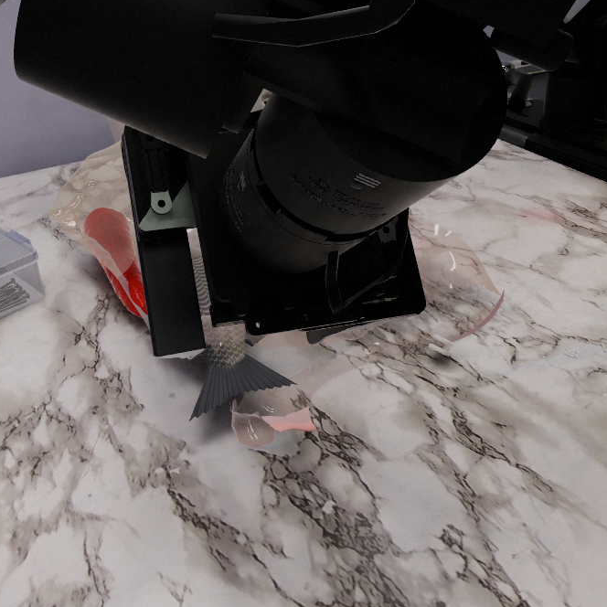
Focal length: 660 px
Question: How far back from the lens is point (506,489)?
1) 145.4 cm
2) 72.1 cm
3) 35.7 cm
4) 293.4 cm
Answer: 3

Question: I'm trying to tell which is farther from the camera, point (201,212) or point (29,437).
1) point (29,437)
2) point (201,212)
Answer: 1

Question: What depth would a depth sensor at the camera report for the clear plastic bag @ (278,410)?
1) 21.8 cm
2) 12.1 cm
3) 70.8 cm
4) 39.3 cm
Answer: 4

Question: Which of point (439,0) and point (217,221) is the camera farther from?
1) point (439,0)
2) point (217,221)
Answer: 2

